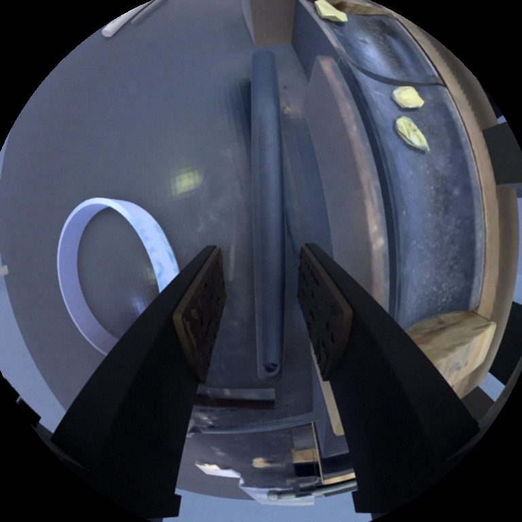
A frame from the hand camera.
gripper cam: up or down to line up with the dark flat bar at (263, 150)? Use a full sentence.
Answer:
As shown by the wrist cam, the gripper reaches the dark flat bar in aim by moving up.
How far ahead of your fingertips is the surface at (274, 176), counting only the way the gripper faces? Use a full sentence.
Answer:
To be level with the surface at (274, 176), the gripper must still advance 0.3 in.
How far must I push the gripper forward so the fingertips line up with the dark flat bar? Use a full sentence.
Answer:
Ignoring sideways offset, the dark flat bar is ahead of the fingertips along the tool axis by 0.4 in.
I need to line up with the surface at (274, 176). How far sideways? Use a full sentence.
Answer:
The lateral offset of the surface at (274, 176) from the gripper fingertips is 0.2 in right.
Which ways, and how much each, should the gripper shift so its fingertips land on the surface at (275, 85)? Use a full sentence.
Answer:
In the end effector's own frame, reaching the surface at (275, 85) takes a move of 0.3 in right, 3.5 in up and 0.8 in forward.
Give me the fingertip distance to the surface at (276, 158). Use a full sentence.
Answer:
Measured at the fingertips, my distance to the surface at (276, 158) is 1.9 in.
